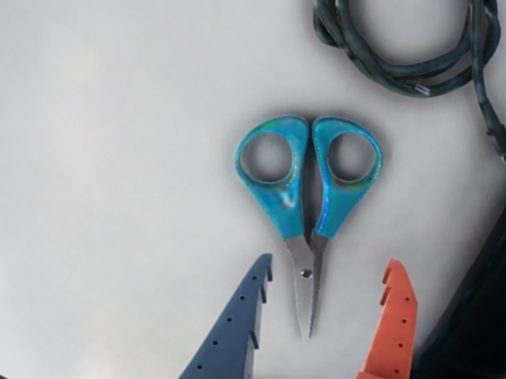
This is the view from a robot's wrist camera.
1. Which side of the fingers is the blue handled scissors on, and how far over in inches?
Left 0.2 in
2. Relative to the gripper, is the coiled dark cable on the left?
No
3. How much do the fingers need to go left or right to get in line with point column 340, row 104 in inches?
Right 0.5 in
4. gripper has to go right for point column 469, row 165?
Yes
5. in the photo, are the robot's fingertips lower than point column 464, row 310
No
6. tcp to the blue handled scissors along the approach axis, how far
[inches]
0.8 in
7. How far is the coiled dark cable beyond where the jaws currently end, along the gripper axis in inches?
1.3 in
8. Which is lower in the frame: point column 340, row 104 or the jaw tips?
The jaw tips
